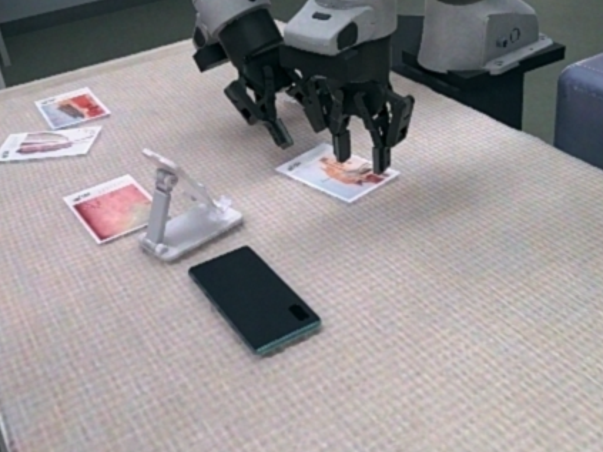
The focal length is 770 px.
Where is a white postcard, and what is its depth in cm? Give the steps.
Location: (26, 144)
Edge pixels: (0, 148), (94, 139)
Size in pixels = sqrt((94 - 0)**2 + (148 - 139)**2) = 94 px
Actual size ~ 13.8 cm
Distance from the camera = focal length * actual size / size in pixels = 770 * 13.8 / 94 = 113.0 cm
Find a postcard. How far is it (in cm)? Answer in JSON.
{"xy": [345, 183], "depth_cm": 95.0}
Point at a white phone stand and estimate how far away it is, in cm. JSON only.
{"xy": [204, 226], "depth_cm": 88.0}
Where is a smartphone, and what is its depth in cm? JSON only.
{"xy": [285, 315], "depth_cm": 72.7}
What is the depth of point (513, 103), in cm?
125.3
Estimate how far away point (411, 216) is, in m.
0.879
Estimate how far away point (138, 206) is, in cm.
94.6
